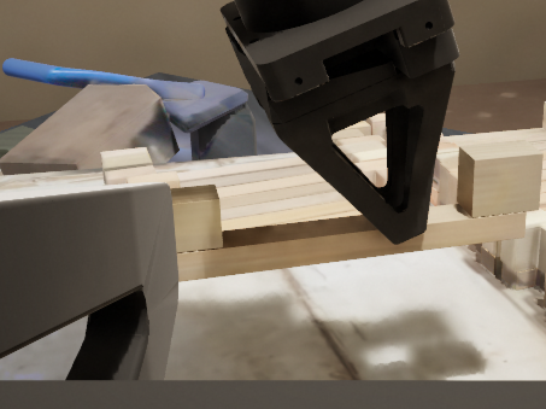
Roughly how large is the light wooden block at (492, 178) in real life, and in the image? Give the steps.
Real size ≈ 3.4 cm
Edge pixels: (458, 182), (542, 174)
Size in the image = √((542 − 458)² + (182 − 174)²) = 84 px
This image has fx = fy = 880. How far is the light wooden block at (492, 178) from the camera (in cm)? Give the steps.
Depth = focal length × real size / size in the image = 880 × 3.4 / 84 = 35.6 cm
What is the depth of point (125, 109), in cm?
101.2
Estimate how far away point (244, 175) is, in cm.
60.7
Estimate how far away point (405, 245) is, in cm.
35.4
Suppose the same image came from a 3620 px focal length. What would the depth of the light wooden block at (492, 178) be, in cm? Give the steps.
Depth = focal length × real size / size in the image = 3620 × 3.4 / 84 = 146.5 cm
